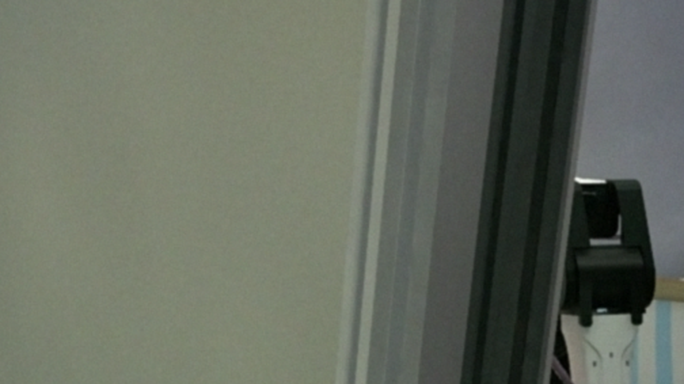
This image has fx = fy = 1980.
(1) camera-to-point at (672, 14) minus camera-to-point at (547, 25)?
A) 1.4m B) 2.1m C) 1.0m D) 3.0m
Solution: A) 1.4m
(2) camera-to-point at (649, 160) minus camera-to-point at (529, 270)?
A) 1.4m B) 2.1m
Solution: A) 1.4m
(3) camera-to-point at (661, 132) minus camera-to-point at (544, 338)?
A) 0.3m B) 1.4m C) 0.7m D) 3.0m
Solution: B) 1.4m
(4) What is the true 3D distance from the point at (529, 270) to the point at (649, 160)?
A) 1.5m B) 3.2m
Solution: A) 1.5m
(5) In this photo, does the point at (664, 41) lie less than 1.2m from the point the shot was taken from?
A) Yes B) No
Solution: B) No
(6) I want to know how far the point at (544, 338) is from the point at (664, 41).
A) 0.7m B) 1.4m
Solution: B) 1.4m
